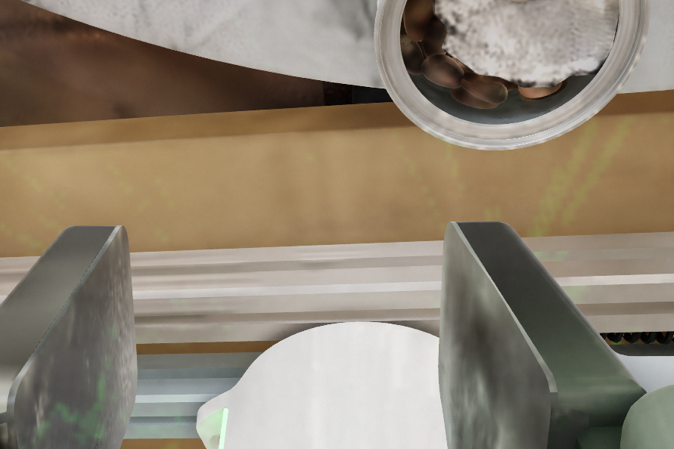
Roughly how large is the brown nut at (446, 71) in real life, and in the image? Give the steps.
Real size ≈ 1.6 cm
Edges: (422, 63), (462, 76)
Size in the image = √((462 − 422)² + (76 − 63)²) = 42 px
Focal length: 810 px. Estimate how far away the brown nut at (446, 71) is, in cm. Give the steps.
Depth = focal length × real size / size in the image = 810 × 1.6 / 42 = 30.9 cm
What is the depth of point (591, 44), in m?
0.271
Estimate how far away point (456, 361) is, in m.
0.081
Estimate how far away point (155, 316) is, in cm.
43.5
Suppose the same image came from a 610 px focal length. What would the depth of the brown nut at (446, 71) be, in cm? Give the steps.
Depth = focal length × real size / size in the image = 610 × 1.6 / 42 = 23.2 cm
